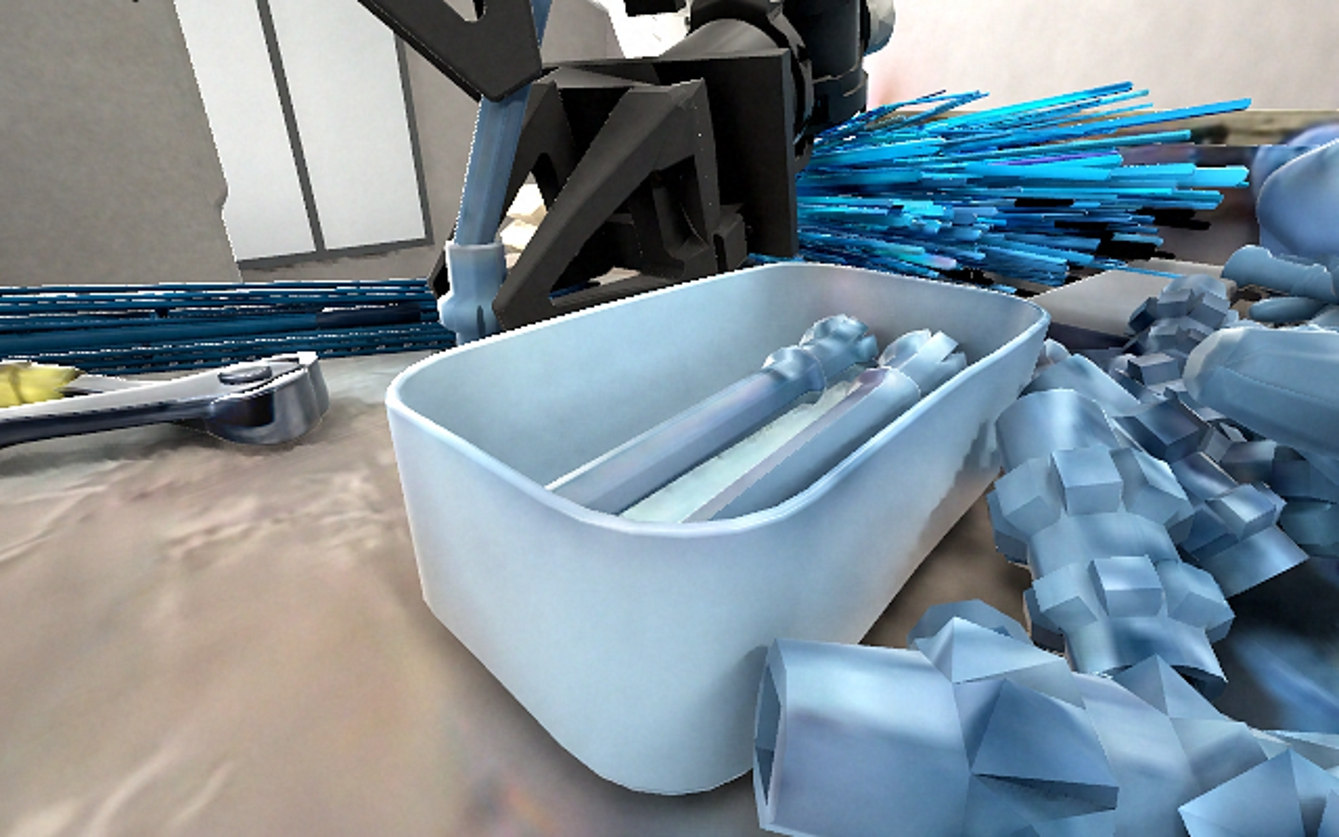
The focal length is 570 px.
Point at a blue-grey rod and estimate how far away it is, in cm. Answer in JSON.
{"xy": [496, 124], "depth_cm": 13.8}
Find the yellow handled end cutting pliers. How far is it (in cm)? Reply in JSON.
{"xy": [289, 390], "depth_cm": 13.4}
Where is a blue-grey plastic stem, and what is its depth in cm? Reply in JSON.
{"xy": [657, 461], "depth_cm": 9.2}
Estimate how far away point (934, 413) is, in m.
0.070
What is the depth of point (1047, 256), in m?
0.263
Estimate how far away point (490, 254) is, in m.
0.150
